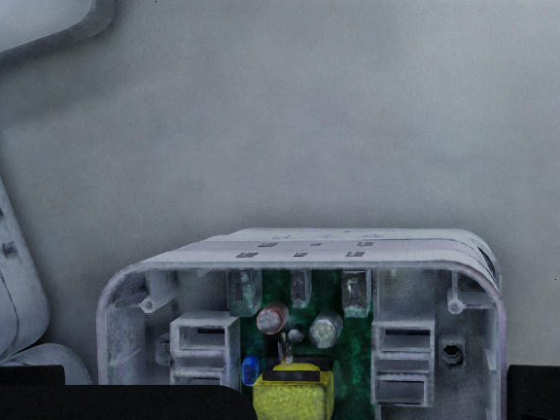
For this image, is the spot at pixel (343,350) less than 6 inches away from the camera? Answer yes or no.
no
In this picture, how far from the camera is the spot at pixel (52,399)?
4.8 inches.
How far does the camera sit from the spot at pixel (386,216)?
About 11.5 inches from the camera.
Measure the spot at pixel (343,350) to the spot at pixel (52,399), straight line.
roughly 4.2 inches
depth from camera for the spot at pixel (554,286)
I'd estimate 11.2 inches.
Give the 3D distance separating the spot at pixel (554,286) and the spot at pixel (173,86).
approx 5.6 inches
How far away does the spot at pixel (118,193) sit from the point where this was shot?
Roughly 12.2 inches from the viewpoint.
